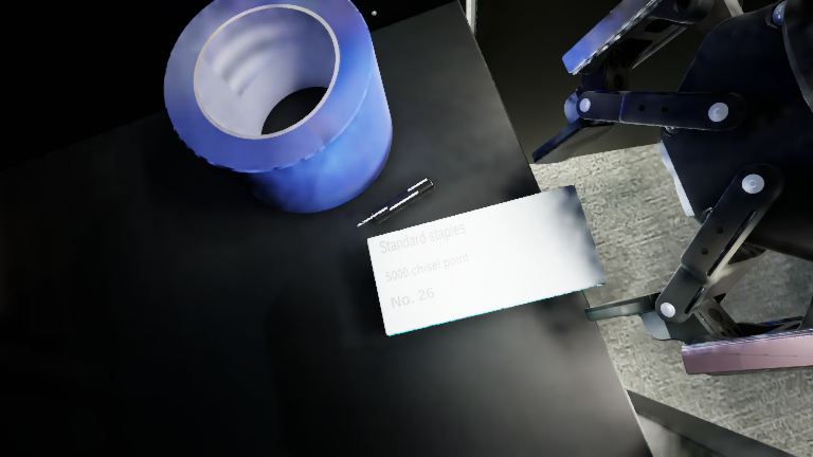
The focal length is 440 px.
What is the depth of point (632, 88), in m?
0.47
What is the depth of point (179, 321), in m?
0.28
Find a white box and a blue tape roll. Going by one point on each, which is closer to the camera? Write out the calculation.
White box: at (530, 236), depth ~ 22.2 cm
Blue tape roll: at (315, 50), depth ~ 26.2 cm
Depths: 22.2 < 26.2
Closer to the camera: white box
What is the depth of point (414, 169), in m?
0.28
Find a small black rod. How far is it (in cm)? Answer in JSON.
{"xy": [391, 208], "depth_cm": 27.2}
